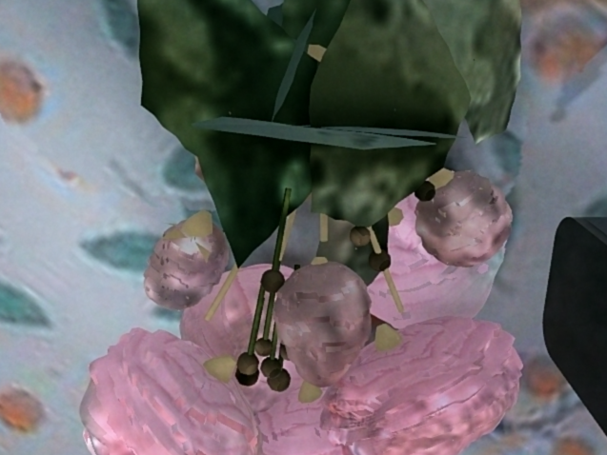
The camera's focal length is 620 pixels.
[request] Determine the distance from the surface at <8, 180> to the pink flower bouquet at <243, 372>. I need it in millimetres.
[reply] 141
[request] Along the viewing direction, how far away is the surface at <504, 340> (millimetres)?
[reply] 197
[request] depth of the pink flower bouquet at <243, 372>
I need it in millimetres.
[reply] 185
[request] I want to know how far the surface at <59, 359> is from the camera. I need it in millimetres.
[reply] 281
